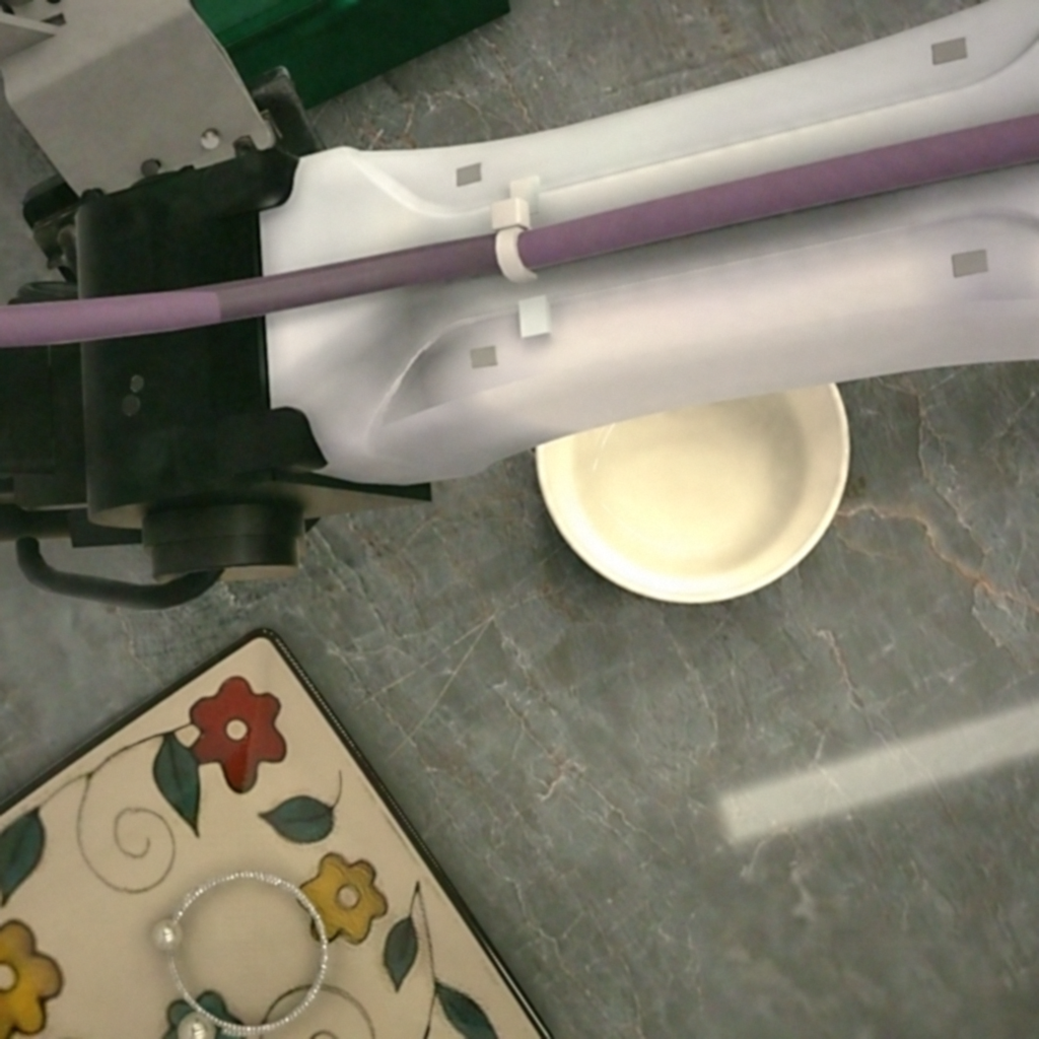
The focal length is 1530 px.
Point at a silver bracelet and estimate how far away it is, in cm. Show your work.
Pixel: (161, 934)
Edges: (223, 874), (265, 1032)
Apparent span = sqrt((265 - 223)**2 + (1032 - 874)**2) = 163 px
Real span ~ 6.4 cm
Distance from the camera = focal length * real span / apparent span = 1530 * 6.4 / 163 = 60.1 cm
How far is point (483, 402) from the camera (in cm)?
27.6
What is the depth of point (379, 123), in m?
0.660
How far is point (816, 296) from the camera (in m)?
0.242
